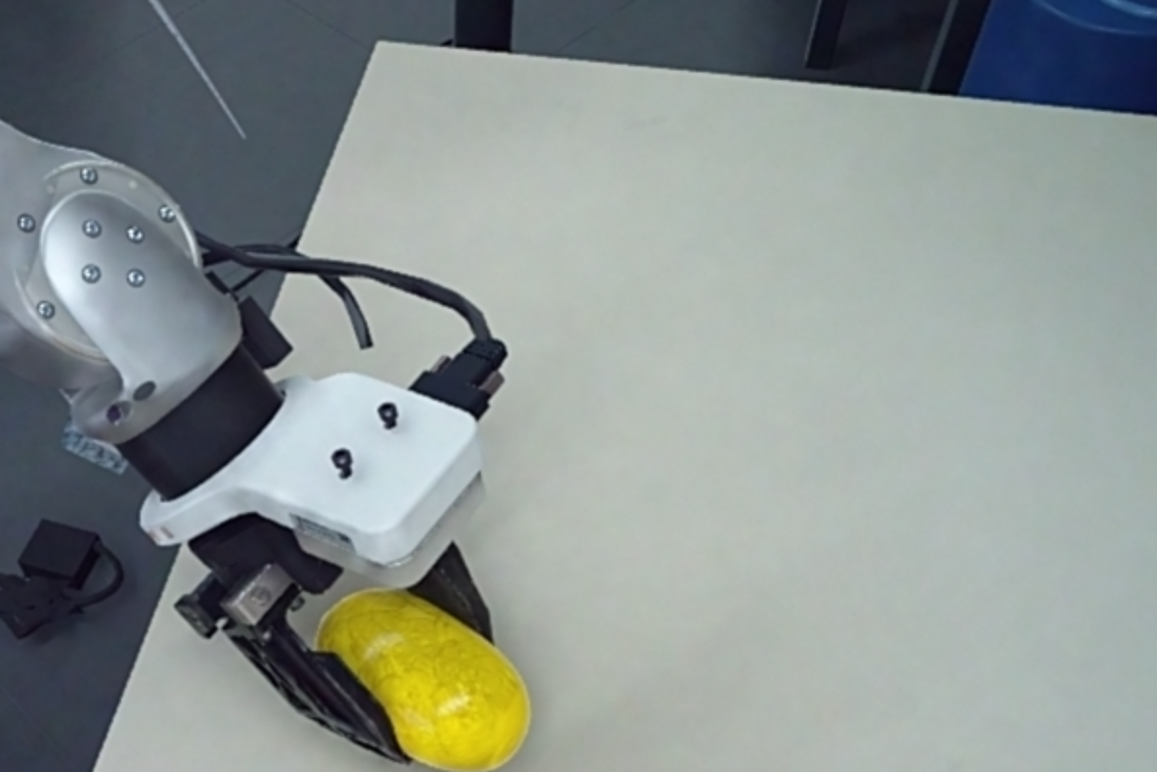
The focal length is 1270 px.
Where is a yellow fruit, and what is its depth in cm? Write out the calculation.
Position in the image: (440, 669)
Endpoints: (356, 592), (505, 761)
Span in pixels = √((505 - 356)² + (761 - 592)²) = 225 px
True span ≈ 7.4 cm
Distance from the camera = focal length · true span / span in pixels = 1270 · 7.4 / 225 = 41.8 cm
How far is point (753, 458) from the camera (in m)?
0.49
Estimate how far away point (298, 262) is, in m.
0.41
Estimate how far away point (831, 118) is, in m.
0.60
